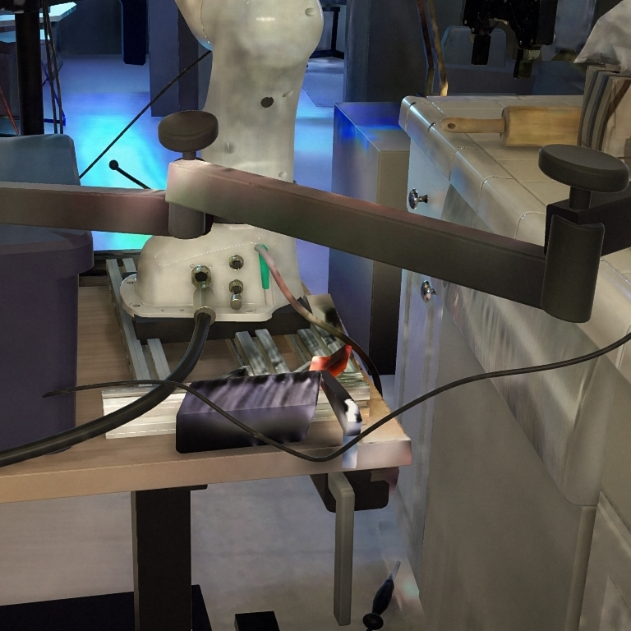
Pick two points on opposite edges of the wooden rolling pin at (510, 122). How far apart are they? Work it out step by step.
True span ≈ 5.6 cm
Edge pixels: (510, 105), (510, 146)
Span in pixels = 146 - 105 = 41 px
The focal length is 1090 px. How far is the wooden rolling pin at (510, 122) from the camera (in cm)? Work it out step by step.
Depth = focal length · true span / span in pixels = 1090 · 5.6 / 41 = 148.9 cm
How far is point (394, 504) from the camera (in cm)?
208.2
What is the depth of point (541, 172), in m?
1.405
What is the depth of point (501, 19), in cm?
134.3
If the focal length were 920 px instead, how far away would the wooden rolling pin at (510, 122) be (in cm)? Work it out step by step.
Depth = focal length · true span / span in pixels = 920 · 5.6 / 41 = 125.7 cm
